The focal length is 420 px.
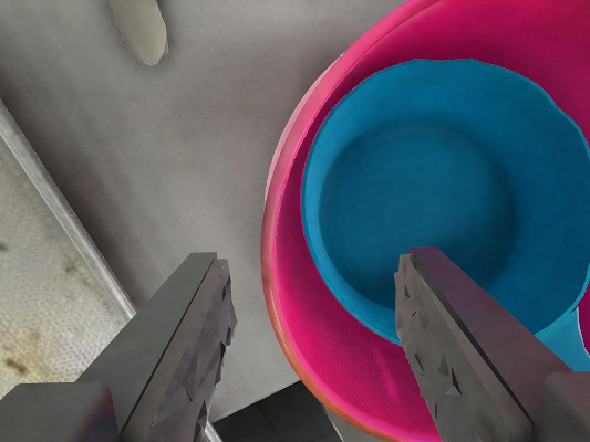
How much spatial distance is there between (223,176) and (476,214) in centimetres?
10.0

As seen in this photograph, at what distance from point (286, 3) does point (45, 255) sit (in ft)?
0.429

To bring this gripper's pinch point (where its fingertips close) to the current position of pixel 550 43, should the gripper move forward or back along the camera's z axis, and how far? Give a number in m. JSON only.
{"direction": "forward", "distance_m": 0.045}

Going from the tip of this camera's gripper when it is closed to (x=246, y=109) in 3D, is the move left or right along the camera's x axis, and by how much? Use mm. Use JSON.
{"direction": "left", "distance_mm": 22}

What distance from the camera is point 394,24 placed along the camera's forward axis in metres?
0.080

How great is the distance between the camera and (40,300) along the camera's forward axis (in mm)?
165

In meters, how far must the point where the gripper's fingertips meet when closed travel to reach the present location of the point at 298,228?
0.083

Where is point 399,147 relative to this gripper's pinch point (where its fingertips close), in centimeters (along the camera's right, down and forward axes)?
(3.7, -4.2, 9.2)

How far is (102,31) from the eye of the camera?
0.147 m

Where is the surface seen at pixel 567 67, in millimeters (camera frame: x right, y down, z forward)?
(80, -45, 123)

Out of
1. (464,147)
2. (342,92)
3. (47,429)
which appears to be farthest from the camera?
(464,147)

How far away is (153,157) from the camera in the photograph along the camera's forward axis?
0.161m

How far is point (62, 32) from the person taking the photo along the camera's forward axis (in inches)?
5.73

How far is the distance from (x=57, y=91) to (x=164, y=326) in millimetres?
137

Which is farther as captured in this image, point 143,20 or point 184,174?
point 184,174

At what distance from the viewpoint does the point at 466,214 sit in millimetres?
161

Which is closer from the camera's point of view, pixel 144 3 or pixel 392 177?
pixel 144 3

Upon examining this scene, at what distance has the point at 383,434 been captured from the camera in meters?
0.107

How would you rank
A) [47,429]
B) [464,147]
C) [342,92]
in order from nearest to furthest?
[47,429] → [342,92] → [464,147]

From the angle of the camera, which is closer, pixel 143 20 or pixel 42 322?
pixel 143 20

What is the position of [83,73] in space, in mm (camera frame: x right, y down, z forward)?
(-75, -52, 150)

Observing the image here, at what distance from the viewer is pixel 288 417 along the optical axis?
3.415 feet

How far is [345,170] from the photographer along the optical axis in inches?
6.45

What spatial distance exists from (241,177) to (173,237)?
1.46 inches

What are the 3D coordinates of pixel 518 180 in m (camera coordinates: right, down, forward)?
(0.082, -0.015, 0.152)

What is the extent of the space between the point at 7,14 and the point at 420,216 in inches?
6.34
